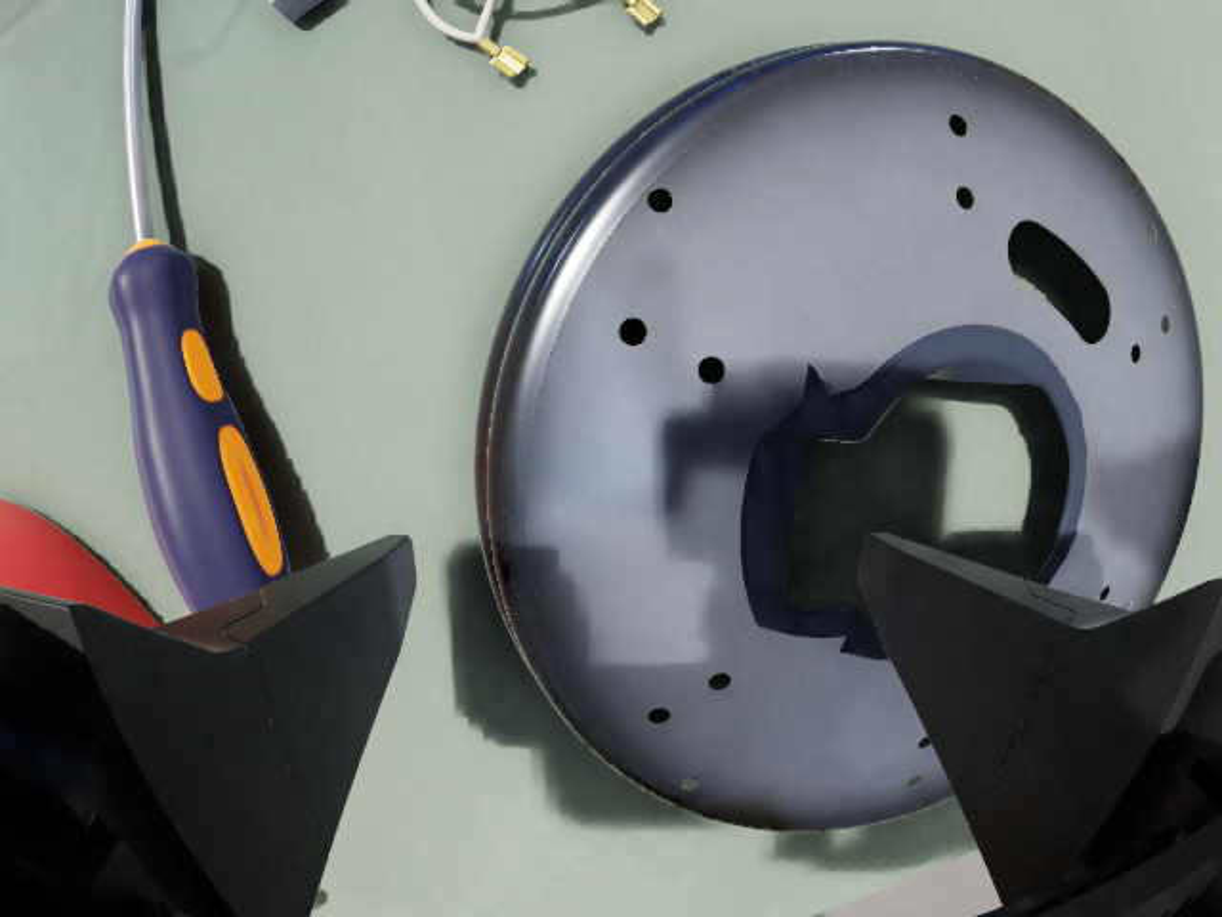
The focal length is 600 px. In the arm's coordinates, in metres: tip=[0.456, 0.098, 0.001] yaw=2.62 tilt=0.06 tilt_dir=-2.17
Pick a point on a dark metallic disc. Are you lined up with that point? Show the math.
Dark metallic disc: pixel (862, 255)
Where the gripper would land: (637, 530)
Offset right in the picture ≈ 0.046 m
Offset up in the picture ≈ 0.060 m
Picture right, in the arm's axes = (cos(yaw), sin(yaw)) = (cos(2.62), sin(2.62)) = (-0.867, 0.498)
Picture up, in the arm's axes = (-sin(yaw), cos(yaw)) = (-0.498, -0.867)
Move = offset right · picture right + offset up · picture up = 0.046 · (-0.867, 0.498) + 0.060 · (-0.498, -0.867) = (-0.070, -0.029) m
Goal = tip + move = (0.456, 0.098) + (-0.070, -0.029) = (0.386, 0.069) m
Distance to move = √((-0.070)² + (-0.029)²) = 0.076 m
Lined up (within 0.02 m)? 0.076 ≥ 0.02, so no
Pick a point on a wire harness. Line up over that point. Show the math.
Wire harness: pixel (510, 56)
Where the gripper would land: (637, 530)
Offset right in the picture ≈ -0.031 m
Offset up in the picture ≈ 0.110 m
Picture right, in the arm's axes = (cos(yaw), sin(yaw)) = (cos(2.62), sin(2.62)) = (-0.867, 0.498)
Picture up, in the arm's axes = (-sin(yaw), cos(yaw)) = (-0.498, -0.867)
Move = offset right · picture right + offset up · picture up = -0.031 · (-0.867, 0.498) + 0.110 · (-0.498, -0.867) = (-0.028, -0.111) m
Goal = tip + move = (0.456, 0.098) + (-0.028, -0.111) = (0.428, -0.013) m
Distance to move = √((-0.028)² + (-0.111)²) = 0.114 m
Lined up before moving (within 0.02 m)? 0.114 ≥ 0.02, so no
